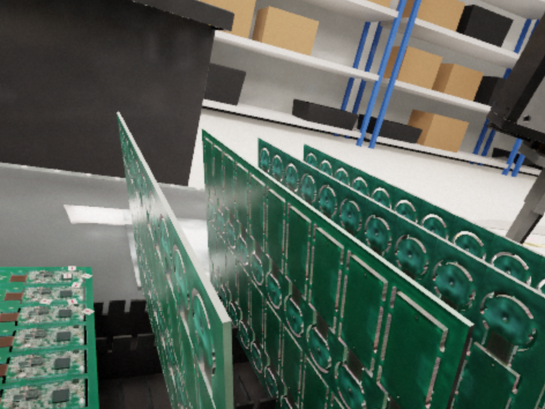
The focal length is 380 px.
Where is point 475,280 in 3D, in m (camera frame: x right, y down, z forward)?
(0.069, 0.026, 0.134)

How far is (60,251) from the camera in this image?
14.13 inches

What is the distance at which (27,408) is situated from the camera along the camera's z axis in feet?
0.546

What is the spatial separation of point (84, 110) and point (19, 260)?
37.2 centimetres

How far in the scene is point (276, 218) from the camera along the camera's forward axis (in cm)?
17.3

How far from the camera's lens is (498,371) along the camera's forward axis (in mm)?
131

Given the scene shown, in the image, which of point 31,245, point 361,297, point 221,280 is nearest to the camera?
point 361,297

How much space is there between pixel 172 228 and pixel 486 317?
0.108 metres

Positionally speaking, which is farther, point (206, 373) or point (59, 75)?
point (59, 75)

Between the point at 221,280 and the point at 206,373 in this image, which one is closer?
the point at 206,373

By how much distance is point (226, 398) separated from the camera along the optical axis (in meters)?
0.072

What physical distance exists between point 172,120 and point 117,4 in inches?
8.14

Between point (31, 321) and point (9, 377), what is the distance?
41 mm

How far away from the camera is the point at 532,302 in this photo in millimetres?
117

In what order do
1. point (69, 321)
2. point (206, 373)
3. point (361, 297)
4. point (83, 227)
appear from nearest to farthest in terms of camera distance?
point (206, 373) < point (361, 297) < point (69, 321) < point (83, 227)

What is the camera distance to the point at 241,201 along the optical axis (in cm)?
21.3

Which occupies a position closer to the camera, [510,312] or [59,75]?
[510,312]

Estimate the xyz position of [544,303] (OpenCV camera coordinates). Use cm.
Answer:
(7.9, 2.9, 11.3)

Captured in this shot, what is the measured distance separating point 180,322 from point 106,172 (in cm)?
64.1

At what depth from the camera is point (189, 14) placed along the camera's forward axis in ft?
1.997

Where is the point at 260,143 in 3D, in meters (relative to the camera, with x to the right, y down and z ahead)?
(-0.009, -0.045, 0.286)

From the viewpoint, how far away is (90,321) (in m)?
0.228

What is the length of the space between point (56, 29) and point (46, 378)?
1.828 feet
